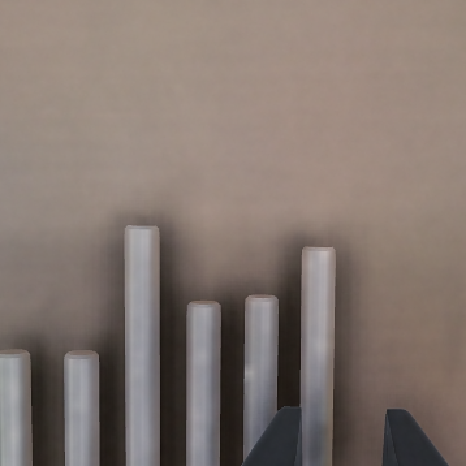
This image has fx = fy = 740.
Is the spot at pixel (311, 344) less than 1 inch from the gripper's fingertips?
A) Yes
B) No

A

how much do we shift the wrist sideways to center the fingers on the spot at pixel (18, 393)
A) 2.0 inches to the right
B) 2.0 inches to the left

B

How much lateral travel brings the tool tip in line with the spot at pixel (250, 326)? Measure in inches.

0.6 inches to the left.

Tell me how much farther the gripper must advance to line up with the spot at pixel (250, 326). Measure in inches.

0.5 inches.

